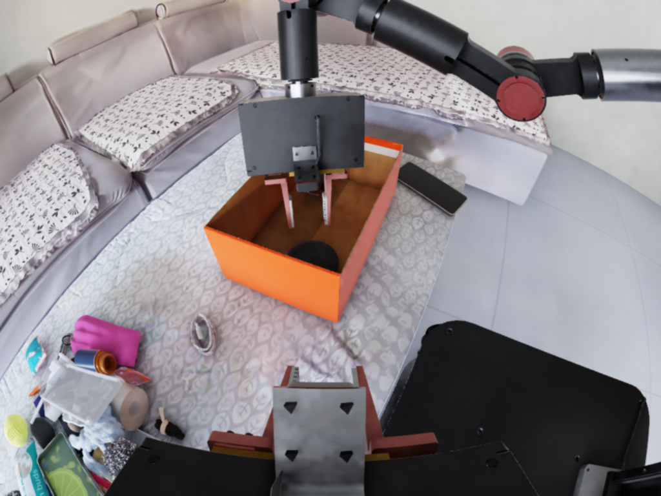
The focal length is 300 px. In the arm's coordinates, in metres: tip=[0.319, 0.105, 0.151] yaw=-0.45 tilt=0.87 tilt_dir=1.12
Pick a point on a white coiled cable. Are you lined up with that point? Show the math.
White coiled cable: pixel (197, 344)
Where the gripper would land, going straight down: (327, 417)
Gap right in the picture ~ -0.172 m
Gap up in the picture ~ 0.081 m
Picture right, in the arm's axes = (cos(yaw), sin(yaw)) = (cos(-0.45), sin(-0.45)) = (0.900, -0.435)
Picture up, in the arm's axes = (-sin(yaw), cos(yaw)) = (0.435, 0.900)
Move = gap right * picture right + gap up * picture up = -0.172 * (0.900, -0.435) + 0.081 * (0.435, 0.900) = (-0.120, 0.148) m
Target = tip + move = (0.319, 0.105) + (-0.120, 0.148) = (0.199, 0.253) m
Distance to move = sqrt((-0.120)**2 + 0.148**2) = 0.191 m
Lined up (within 0.02 m)? 0.191 >= 0.02, so no
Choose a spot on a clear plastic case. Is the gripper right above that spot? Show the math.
Clear plastic case: pixel (91, 392)
Where the gripper would land, going straight down: (327, 417)
Gap right in the picture ~ -0.284 m
Gap up in the picture ~ -0.022 m (as if seen from straight overhead; perspective puts the point's pixel above the landing spot)
Picture right, in the arm's axes = (cos(yaw), sin(yaw)) = (cos(-0.45), sin(-0.45)) = (0.900, -0.435)
Picture up, in the arm's axes = (-sin(yaw), cos(yaw)) = (0.435, 0.900)
Move = gap right * picture right + gap up * picture up = -0.284 * (0.900, -0.435) + (-0.022) * (0.435, 0.900) = (-0.265, 0.104) m
Target = tip + move = (0.319, 0.105) + (-0.265, 0.104) = (0.054, 0.209) m
Distance to move = sqrt((-0.265)**2 + 0.104**2) = 0.285 m
Lined up (within 0.02 m)? 0.285 >= 0.02, so no
